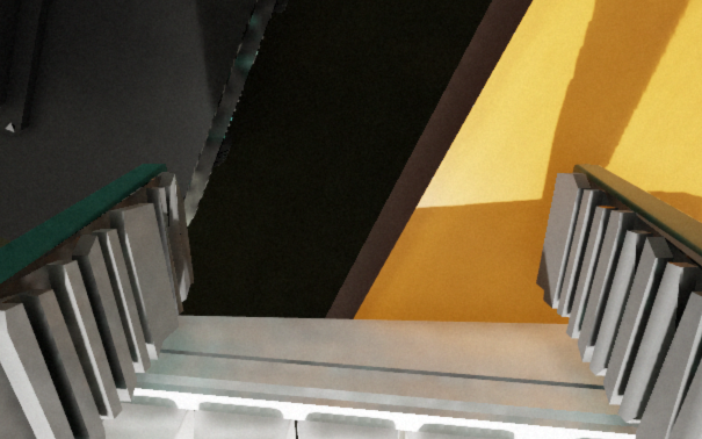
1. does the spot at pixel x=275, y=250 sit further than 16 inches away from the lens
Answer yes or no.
Yes
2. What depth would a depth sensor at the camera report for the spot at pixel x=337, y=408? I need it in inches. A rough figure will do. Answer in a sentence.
It's 3 inches away.
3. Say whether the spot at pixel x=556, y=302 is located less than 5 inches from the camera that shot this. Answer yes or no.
Yes
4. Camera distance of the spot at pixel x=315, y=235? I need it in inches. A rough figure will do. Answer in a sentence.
I'd estimate 37 inches.
